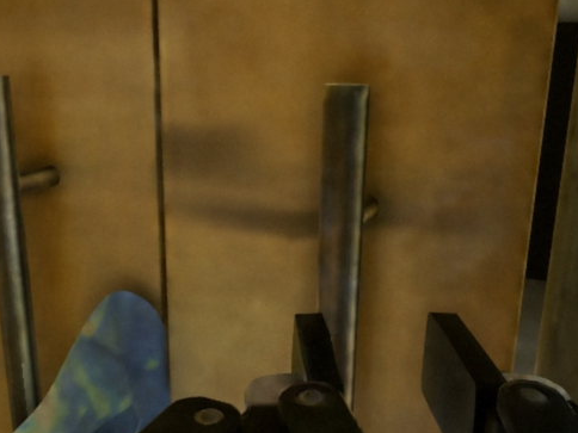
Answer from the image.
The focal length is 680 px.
Pixel (461,28) appears at a camera distance of 0.188 m.
When pixel (290,112) and pixel (130,285) are compared by distance to the camera, the closer is pixel (290,112).
The real-world distance between pixel (502,69) and pixel (290,112) is approximately 0.062 m.
In camera coordinates, pixel (399,344) has a depth of 0.215 m.
Measured from the camera, pixel (502,69) is 0.186 m away.
Subtracting the depth of pixel (498,184) from that of pixel (94,189) gives 0.054 m.
